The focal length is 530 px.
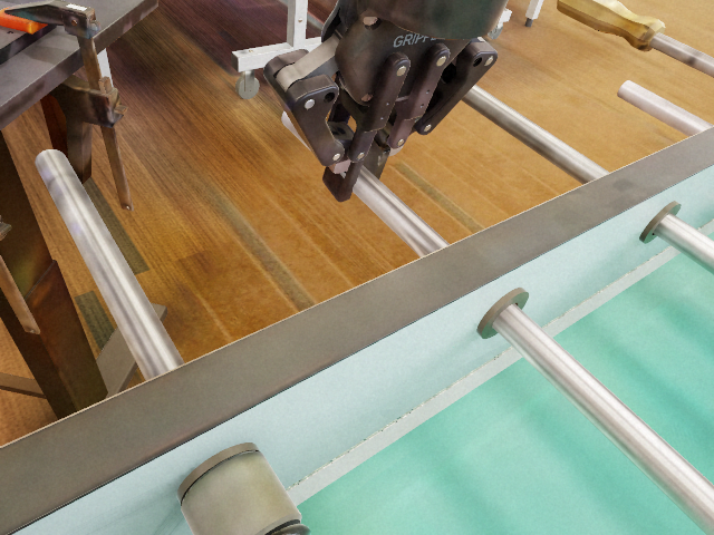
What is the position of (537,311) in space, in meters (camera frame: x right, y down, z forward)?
(0.103, 0.025, 0.302)

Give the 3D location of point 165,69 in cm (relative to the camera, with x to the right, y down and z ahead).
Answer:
(-73.2, -75.8, 202.2)

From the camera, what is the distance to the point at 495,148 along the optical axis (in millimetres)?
1962

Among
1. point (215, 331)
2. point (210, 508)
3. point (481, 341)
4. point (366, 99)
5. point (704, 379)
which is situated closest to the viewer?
point (210, 508)

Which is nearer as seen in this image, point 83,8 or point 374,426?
point 374,426

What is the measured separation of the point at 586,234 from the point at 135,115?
1.813 m

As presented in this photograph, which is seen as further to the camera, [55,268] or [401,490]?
[55,268]

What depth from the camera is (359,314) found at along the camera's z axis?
20.1 centimetres

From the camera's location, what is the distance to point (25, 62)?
20.27 inches

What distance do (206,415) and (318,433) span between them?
0.067m

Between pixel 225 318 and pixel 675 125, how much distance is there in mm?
1020

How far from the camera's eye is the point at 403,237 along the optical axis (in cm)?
29.0

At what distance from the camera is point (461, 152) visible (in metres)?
1.911

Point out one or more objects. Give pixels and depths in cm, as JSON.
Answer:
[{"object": "goalie rod", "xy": [128, 295], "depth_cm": 22.4}]

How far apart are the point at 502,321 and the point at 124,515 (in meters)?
0.173

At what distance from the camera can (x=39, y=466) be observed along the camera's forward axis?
0.147m

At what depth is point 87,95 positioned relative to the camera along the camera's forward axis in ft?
1.881

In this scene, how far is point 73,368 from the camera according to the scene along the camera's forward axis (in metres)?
0.823
